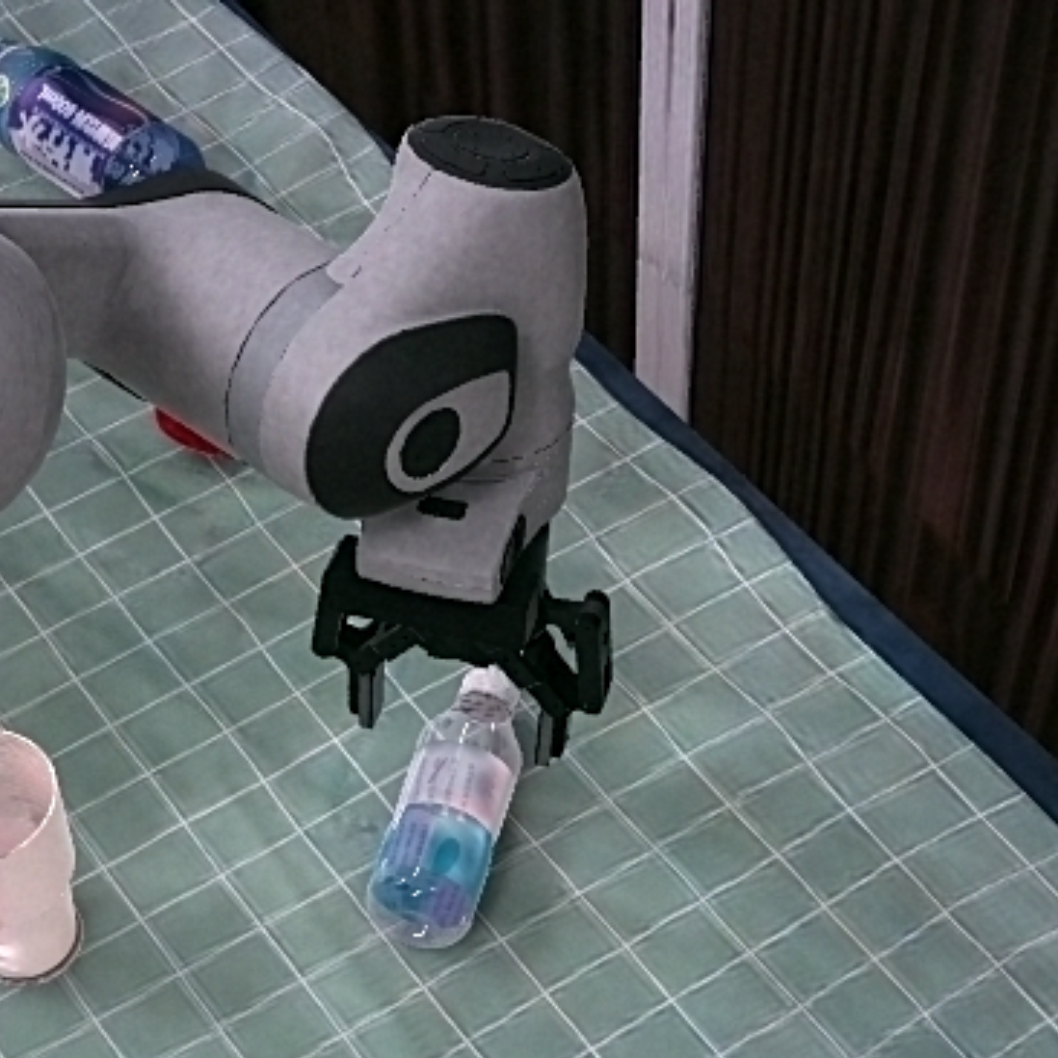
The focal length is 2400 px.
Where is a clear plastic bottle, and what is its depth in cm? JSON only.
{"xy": [452, 842], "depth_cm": 120.3}
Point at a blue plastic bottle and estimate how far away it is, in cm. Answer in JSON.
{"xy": [88, 154], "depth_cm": 147.6}
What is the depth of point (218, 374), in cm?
95.8
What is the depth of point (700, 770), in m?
1.29
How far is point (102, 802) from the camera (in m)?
1.28
